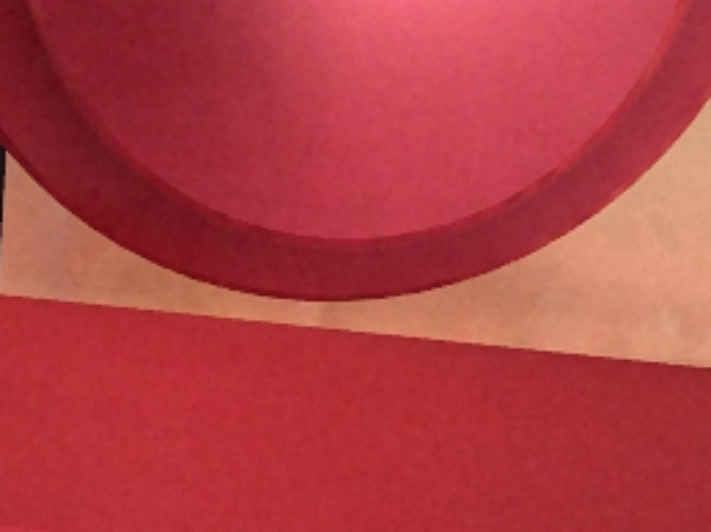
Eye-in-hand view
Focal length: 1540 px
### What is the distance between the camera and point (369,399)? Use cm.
18.9 centimeters from the camera.

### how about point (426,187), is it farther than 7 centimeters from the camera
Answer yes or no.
Yes.

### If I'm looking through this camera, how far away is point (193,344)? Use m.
Depth: 0.195 meters.

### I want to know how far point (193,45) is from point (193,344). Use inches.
Looks like 2.0 inches.

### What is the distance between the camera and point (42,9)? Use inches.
The camera is 6.0 inches from point (42,9).

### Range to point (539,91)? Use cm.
Maybe 16.2 centimeters.

